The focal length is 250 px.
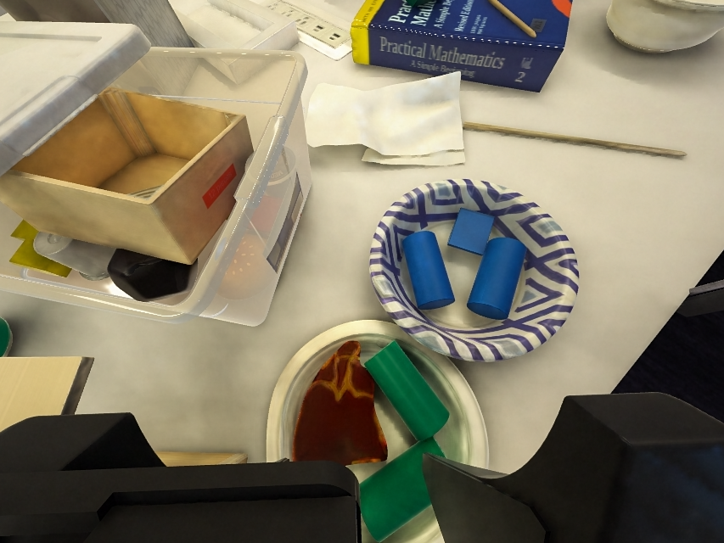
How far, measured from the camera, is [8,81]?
17.5 centimetres

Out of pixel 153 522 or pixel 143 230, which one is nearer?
pixel 153 522

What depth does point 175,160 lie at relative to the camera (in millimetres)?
268

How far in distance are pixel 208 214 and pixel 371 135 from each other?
187 millimetres

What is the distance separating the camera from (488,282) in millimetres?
193

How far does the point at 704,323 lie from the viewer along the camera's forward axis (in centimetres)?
89.5

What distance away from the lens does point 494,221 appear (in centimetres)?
22.8

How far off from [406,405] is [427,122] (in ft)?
0.925

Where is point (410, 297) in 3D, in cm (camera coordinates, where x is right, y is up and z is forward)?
(4.1, -2.3, 21.6)

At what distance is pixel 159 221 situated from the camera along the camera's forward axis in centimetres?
16.0

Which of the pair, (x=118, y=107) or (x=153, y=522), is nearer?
(x=153, y=522)

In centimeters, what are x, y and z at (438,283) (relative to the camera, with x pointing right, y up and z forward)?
(5.8, -1.0, 19.4)

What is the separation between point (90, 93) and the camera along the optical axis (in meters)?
0.167

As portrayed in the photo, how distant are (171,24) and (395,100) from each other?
323 millimetres

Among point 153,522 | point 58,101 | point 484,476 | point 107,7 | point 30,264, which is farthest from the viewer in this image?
point 107,7

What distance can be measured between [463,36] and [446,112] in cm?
9.0

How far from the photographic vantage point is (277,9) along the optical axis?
16.65 inches
